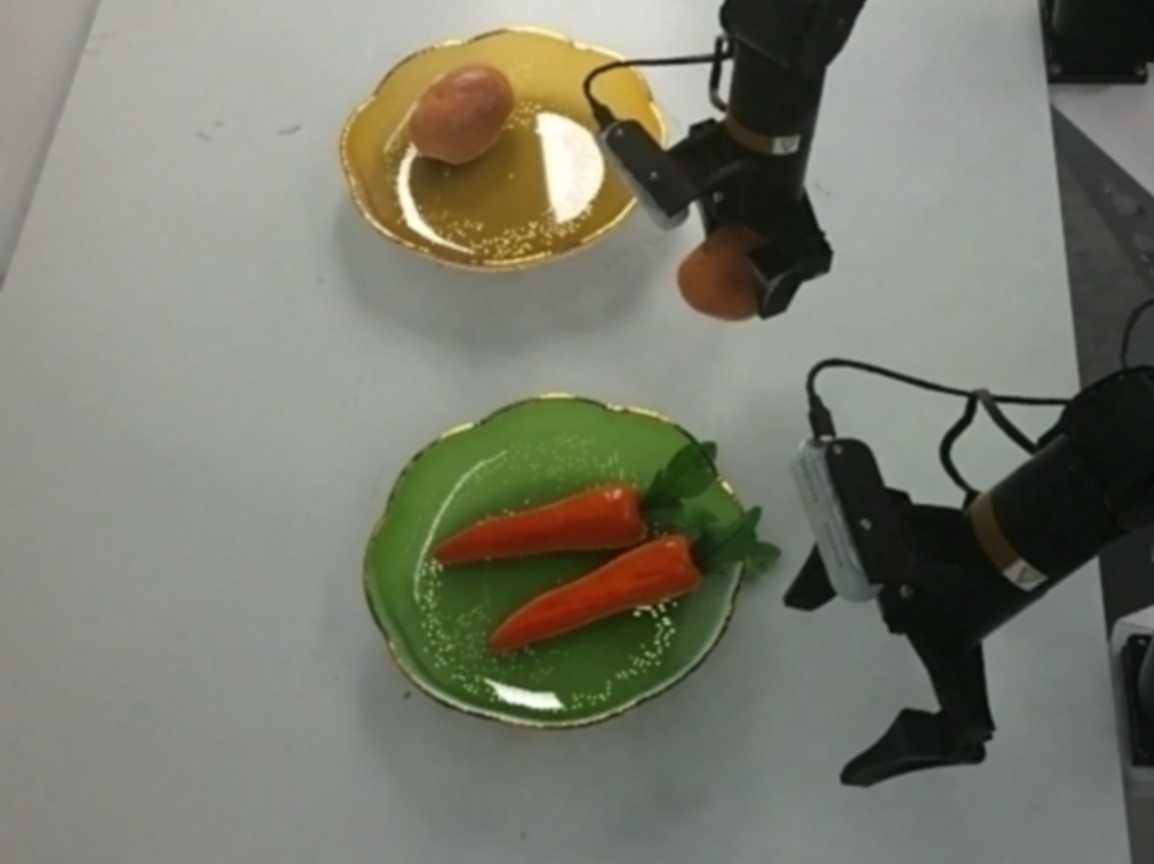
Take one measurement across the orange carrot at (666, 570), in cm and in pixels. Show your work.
True size ≈ 17.5 cm
Edges: (499, 628), (757, 540)
Size in the image = √((757 − 499)² + (628 − 540)²) = 273 px
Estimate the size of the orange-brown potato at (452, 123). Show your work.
True size ≈ 9.2 cm
Edges: (422, 154), (504, 72)
Size in the image = √((504 − 422)² + (154 − 72)²) = 116 px
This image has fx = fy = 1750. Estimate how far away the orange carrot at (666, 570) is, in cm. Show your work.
Distance = focal length × true size / size in the image = 1750 × 17.5 / 273 = 112.2 cm
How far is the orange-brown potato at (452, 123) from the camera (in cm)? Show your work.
Distance = focal length × true size / size in the image = 1750 × 9.2 / 116 = 138.8 cm
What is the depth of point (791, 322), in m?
1.283
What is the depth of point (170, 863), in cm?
105.4
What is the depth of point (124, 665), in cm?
113.1
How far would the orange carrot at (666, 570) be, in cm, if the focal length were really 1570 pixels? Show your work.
Distance = focal length × true size / size in the image = 1570 × 17.5 / 273 = 100.6 cm
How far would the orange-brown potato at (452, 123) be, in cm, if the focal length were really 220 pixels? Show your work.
Distance = focal length × true size / size in the image = 220 × 9.2 / 116 = 17.4 cm
